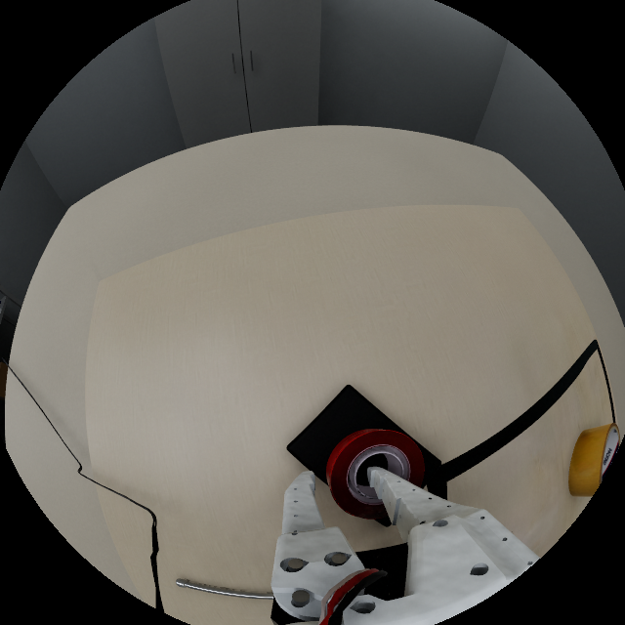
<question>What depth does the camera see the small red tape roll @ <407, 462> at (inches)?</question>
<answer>4.1 in.</answer>
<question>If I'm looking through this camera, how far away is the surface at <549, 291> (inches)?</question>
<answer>It's about 8.0 in away.</answer>
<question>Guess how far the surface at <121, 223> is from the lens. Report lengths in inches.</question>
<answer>Depth: 10.4 in.</answer>
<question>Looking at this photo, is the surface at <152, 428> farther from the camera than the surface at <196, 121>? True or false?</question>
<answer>false</answer>
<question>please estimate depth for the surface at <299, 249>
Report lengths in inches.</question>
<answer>Roughly 8.4 in from the viewpoint.</answer>
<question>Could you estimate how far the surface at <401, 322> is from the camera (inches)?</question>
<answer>7.1 in.</answer>
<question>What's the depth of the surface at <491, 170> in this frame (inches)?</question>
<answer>15.3 in, roughly.</answer>
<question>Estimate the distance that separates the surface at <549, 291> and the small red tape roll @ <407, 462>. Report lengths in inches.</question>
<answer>They're about 12.7 in apart.</answer>
